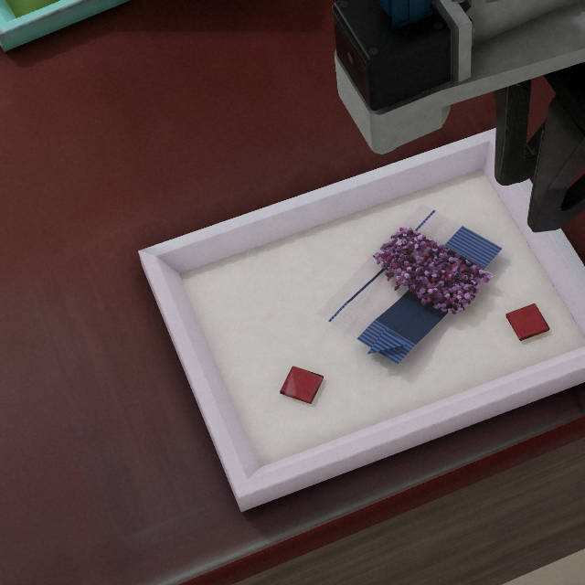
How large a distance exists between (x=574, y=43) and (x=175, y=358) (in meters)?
0.256

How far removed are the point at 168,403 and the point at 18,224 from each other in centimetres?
12.9

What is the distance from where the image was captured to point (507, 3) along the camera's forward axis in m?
0.450

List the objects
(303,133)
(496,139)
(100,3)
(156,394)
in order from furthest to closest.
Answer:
(100,3) > (303,133) > (156,394) > (496,139)

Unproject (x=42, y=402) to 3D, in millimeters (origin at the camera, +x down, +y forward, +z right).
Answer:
(49, 627, -111)

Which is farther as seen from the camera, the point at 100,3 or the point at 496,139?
the point at 100,3

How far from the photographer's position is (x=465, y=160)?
0.676 metres

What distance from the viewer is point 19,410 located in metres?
0.625

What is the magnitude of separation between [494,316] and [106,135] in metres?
0.220

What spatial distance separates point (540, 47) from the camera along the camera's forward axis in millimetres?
455

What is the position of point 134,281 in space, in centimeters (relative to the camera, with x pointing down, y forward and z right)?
(-0.5, 66.1, -7.4)

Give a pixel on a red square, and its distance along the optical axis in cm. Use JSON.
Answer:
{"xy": [523, 318], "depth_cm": 62.7}

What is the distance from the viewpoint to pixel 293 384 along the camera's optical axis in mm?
616

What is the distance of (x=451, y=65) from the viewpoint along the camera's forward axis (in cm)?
44.8

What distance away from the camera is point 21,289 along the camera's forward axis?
663 millimetres

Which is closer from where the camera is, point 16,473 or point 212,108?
point 16,473

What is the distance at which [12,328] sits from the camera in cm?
65.0

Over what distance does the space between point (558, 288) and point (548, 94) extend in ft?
0.403
